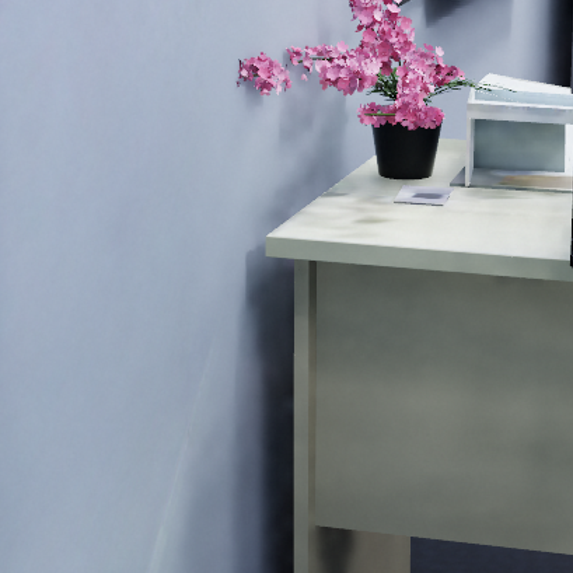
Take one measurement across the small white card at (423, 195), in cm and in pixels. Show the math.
Physical size ~ 6.6 cm
Edge pixels: (398, 194), (449, 197)
Size in the image = sqrt((449 - 398)**2 + (197 - 194)**2) = 51 px
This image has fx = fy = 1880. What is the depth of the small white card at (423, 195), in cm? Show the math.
Distance = focal length * physical size / size in the image = 1880 * 6.6 / 51 = 243.3 cm
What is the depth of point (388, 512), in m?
2.298
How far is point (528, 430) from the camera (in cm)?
223.1
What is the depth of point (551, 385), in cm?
221.1
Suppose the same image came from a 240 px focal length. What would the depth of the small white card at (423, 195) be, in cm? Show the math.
Distance = focal length * physical size / size in the image = 240 * 6.6 / 51 = 31.1 cm
